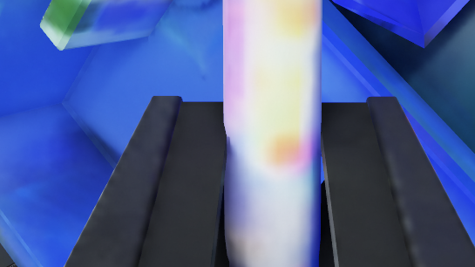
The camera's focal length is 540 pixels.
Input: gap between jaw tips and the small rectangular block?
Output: around 16.7 centimetres
